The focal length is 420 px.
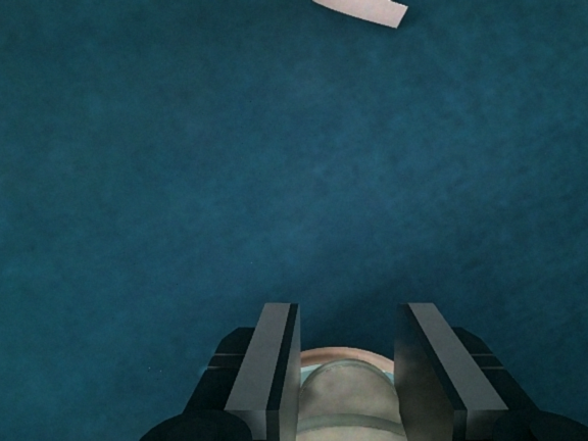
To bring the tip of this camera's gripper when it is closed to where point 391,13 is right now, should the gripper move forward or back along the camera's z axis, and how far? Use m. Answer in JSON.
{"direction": "forward", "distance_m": 0.066}

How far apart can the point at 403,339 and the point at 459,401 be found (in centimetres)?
2.8

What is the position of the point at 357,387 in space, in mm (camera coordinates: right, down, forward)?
(13, 33, 83)

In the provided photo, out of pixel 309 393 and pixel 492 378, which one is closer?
pixel 492 378

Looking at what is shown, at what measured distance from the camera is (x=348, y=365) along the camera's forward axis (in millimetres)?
83

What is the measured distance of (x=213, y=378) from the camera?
65 millimetres

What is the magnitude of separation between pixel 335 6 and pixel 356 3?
1.0cm

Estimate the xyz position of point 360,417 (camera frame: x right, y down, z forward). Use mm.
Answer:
(13, 39, 83)

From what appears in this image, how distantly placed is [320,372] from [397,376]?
1.6 cm

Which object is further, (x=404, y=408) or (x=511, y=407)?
(x=404, y=408)

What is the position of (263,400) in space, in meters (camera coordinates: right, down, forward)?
(-0.004, 0.022, 0.052)

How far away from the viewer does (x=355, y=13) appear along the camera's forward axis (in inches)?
6.08

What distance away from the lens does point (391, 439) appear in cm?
8.1

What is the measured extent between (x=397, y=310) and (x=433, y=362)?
0.025 m

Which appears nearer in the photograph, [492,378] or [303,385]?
[492,378]

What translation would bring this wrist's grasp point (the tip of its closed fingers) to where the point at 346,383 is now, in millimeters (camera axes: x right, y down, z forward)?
(0, 5, 2)

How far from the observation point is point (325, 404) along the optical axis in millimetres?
84

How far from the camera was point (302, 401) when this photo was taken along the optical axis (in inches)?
3.31

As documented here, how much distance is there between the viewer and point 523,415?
0.046 metres

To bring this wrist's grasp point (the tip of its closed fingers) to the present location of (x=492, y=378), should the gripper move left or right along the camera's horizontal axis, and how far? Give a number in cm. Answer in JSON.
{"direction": "right", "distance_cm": 1.9}

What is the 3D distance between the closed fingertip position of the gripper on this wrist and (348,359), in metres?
0.005

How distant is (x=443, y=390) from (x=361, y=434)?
3.5 centimetres

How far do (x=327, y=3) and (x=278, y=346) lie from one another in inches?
5.33

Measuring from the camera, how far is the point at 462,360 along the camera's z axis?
0.059 meters

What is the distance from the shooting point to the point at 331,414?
0.084 m
